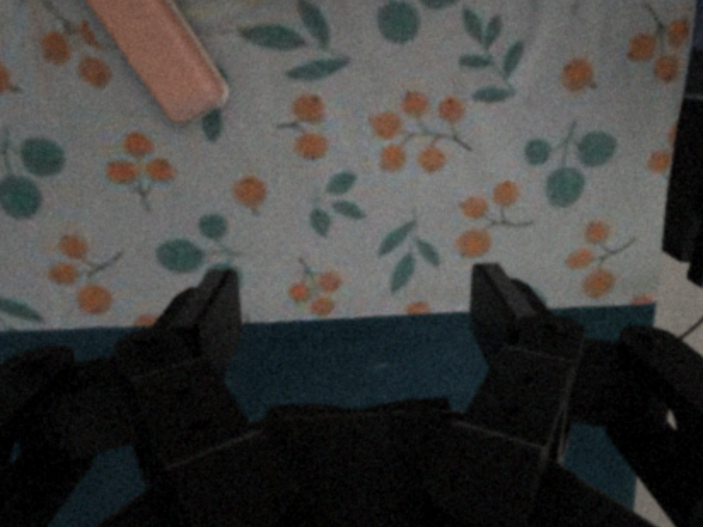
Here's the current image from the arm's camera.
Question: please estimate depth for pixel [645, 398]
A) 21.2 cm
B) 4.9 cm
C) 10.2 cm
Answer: C)

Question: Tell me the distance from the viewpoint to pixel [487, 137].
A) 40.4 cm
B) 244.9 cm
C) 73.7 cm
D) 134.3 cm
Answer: A)

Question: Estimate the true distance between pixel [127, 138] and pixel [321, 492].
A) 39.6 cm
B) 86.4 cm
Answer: A)

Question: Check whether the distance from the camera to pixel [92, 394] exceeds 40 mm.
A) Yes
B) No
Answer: A)

